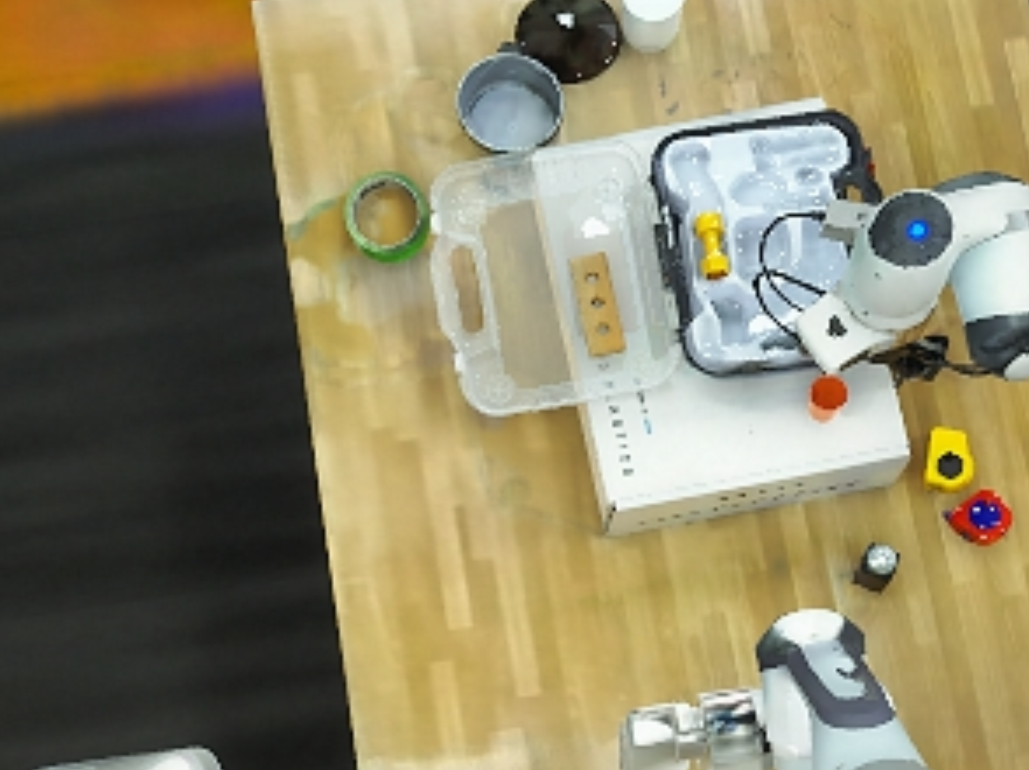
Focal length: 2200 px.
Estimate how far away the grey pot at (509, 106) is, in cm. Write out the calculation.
Real size: about 12.3 cm
Edges: (455, 107), (559, 88)
Apparent size = sqrt((559 - 455)^2 + (107 - 88)^2) = 106 px
Depth = focal length * real size / apparent size = 2200 * 12.3 / 106 = 255.3 cm
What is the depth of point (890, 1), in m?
2.60
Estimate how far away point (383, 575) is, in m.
2.46
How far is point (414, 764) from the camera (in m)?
2.42
